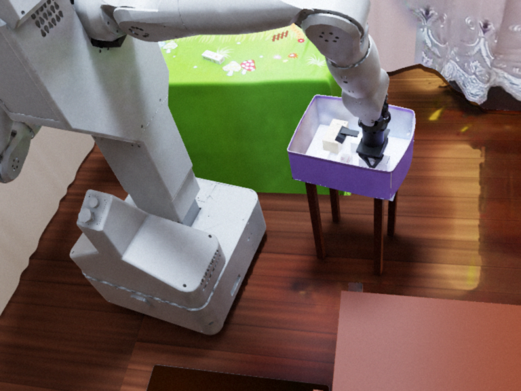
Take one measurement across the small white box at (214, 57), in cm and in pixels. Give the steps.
Real size: about 8.6 cm
Endpoints: (202, 53), (224, 61)
Size in the image = sqrt((224 - 202)^2 + (61 - 53)^2) = 23 px
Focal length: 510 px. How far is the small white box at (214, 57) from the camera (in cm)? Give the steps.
Distance = focal length * real size / size in the image = 510 * 8.6 / 23 = 190.7 cm
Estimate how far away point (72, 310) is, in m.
1.973
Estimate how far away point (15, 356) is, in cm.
189.3
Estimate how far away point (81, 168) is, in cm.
244.6
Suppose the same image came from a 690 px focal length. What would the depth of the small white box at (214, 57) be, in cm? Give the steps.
Distance = focal length * real size / size in the image = 690 * 8.6 / 23 = 258.0 cm
